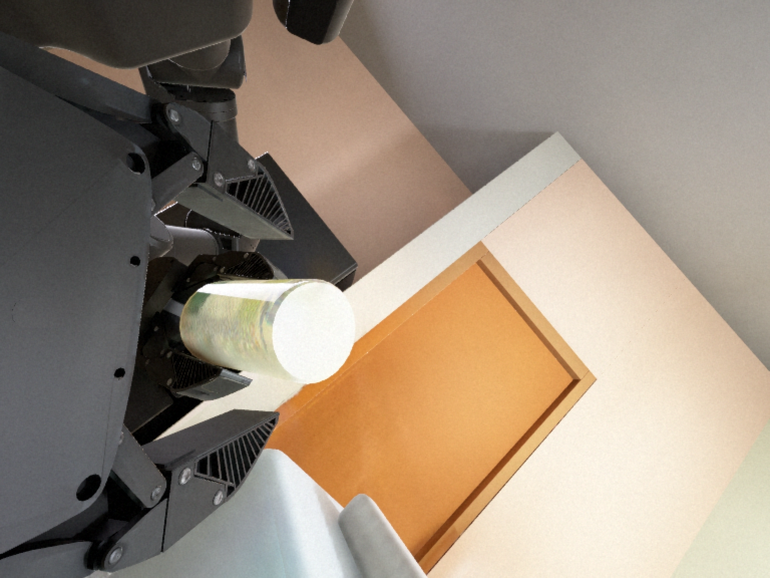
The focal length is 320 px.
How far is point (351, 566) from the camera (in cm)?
19.0
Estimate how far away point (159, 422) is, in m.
1.056
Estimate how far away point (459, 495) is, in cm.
100.3
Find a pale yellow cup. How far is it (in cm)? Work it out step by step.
Pixel: (309, 314)
Endpoints: (267, 280), (267, 376)
Size in pixels = 376 − 280 = 96 px
True size ≈ 5.4 cm
Depth = focal length × true size / size in pixels = 320 × 5.4 / 96 = 18.0 cm
